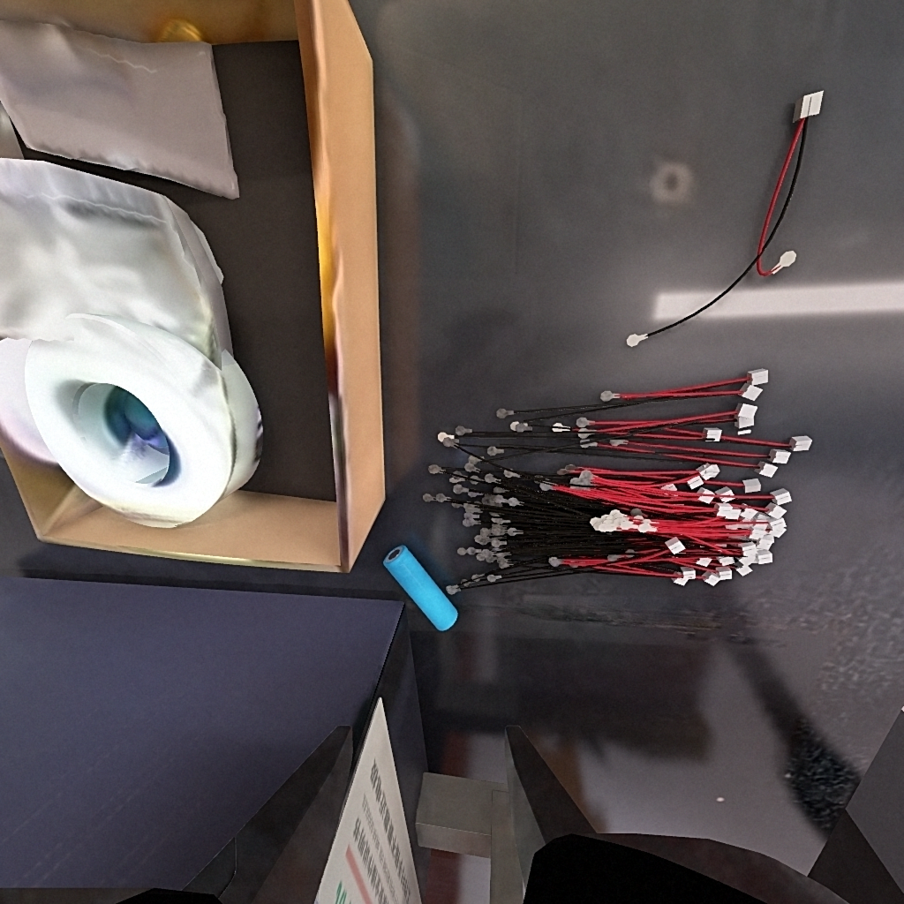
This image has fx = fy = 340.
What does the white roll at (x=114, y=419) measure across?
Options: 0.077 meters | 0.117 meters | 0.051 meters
0.077 meters
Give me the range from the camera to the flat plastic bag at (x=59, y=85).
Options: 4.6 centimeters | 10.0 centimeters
10.0 centimeters
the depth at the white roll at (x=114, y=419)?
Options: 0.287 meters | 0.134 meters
0.134 meters
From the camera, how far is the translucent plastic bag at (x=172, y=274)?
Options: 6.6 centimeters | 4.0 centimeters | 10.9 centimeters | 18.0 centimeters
10.9 centimeters
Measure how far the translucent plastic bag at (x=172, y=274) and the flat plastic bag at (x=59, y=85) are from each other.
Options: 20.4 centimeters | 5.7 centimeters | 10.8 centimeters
5.7 centimeters
